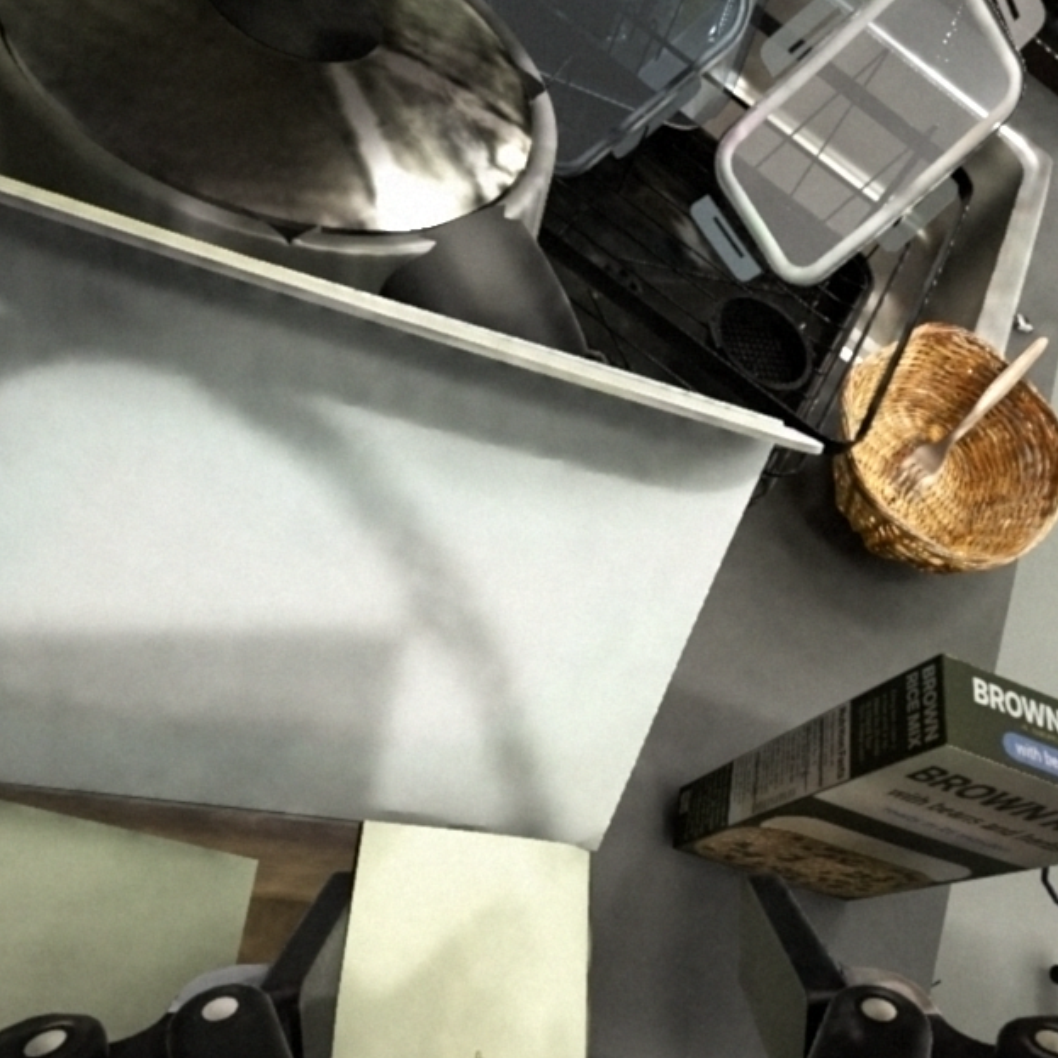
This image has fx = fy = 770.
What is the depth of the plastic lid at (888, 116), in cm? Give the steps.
Physical span: about 14.5 cm
Endpoints: (796, 15), (957, 191)
Span in pixels = sqrt((957 - 796)^2 + (191 - 15)^2) = 239 px
Depth = focal length * physical span / span in pixels = 770 * 14.5 / 239 = 46.7 cm
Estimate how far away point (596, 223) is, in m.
0.524
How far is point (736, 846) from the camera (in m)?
0.351
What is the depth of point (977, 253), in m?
0.839
